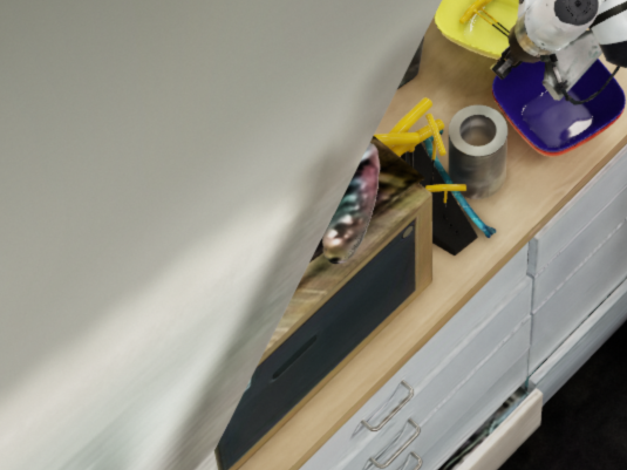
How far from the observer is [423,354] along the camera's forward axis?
4577 mm

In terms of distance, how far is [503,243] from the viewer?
4557 millimetres

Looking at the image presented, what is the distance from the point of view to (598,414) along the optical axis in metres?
5.36

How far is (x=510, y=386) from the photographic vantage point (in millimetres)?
5055

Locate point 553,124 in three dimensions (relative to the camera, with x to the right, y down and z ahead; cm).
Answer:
(42.3, -19.4, 464.9)

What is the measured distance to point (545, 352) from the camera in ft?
16.73

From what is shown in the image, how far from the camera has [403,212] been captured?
4.24 meters

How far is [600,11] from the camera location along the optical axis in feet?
13.92

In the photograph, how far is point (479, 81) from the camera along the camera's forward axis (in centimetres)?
471.3

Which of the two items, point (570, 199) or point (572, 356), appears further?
point (572, 356)

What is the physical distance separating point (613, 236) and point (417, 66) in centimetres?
54.1

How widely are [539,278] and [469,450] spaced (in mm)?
467

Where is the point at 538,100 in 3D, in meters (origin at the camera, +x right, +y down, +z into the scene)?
(0.399, -0.239, 4.674)

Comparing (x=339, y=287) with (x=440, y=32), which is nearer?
(x=339, y=287)

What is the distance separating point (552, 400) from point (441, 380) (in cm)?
72.8

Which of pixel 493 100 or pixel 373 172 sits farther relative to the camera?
pixel 493 100

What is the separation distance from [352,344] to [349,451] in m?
0.27
